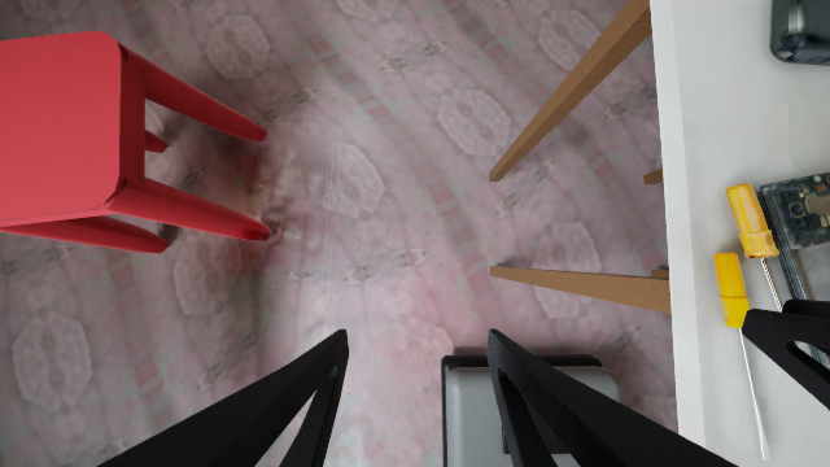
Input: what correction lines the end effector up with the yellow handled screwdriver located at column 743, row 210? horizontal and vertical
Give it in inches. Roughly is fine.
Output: right 9, up 1
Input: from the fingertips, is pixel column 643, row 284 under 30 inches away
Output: yes
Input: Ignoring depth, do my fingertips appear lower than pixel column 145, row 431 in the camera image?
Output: no
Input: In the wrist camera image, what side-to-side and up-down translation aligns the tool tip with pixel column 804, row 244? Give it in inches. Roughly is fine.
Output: right 11, up 1
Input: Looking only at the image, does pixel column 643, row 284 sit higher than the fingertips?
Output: yes
